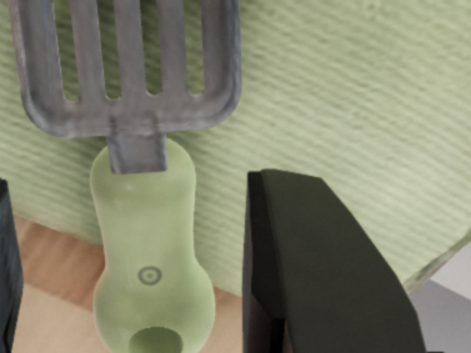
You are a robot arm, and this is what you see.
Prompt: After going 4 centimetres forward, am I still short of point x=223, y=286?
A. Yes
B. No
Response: B

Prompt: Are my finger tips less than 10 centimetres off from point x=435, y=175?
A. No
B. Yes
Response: B

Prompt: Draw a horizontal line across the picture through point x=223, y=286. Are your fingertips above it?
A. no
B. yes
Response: B

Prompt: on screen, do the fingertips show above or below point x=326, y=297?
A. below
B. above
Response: B

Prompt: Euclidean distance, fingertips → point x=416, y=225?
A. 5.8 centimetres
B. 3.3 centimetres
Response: A

